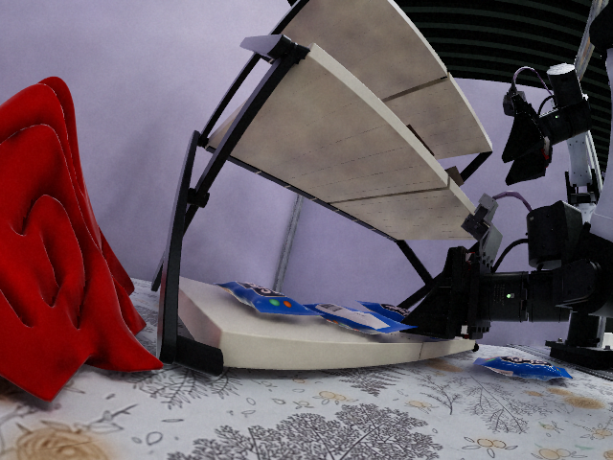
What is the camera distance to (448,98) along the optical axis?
0.385 meters

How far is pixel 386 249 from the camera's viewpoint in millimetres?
777

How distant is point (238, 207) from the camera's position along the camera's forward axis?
0.662m

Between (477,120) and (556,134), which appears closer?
(556,134)

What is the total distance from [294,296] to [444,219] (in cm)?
56.9

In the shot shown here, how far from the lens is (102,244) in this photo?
16.1 cm

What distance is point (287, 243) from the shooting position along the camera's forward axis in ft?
2.867

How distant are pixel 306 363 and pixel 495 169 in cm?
85.0

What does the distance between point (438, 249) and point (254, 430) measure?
745mm

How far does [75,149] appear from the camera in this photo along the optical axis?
0.101 m

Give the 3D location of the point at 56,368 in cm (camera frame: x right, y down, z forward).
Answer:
(-8.2, 4.5, 5.2)

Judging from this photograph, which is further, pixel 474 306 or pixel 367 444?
pixel 474 306

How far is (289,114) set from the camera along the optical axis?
0.245m

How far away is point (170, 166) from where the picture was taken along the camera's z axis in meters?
0.461

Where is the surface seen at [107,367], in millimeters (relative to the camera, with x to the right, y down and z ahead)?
(-88, 61, 85)

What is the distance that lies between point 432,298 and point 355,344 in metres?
0.144

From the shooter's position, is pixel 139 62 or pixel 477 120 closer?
pixel 139 62
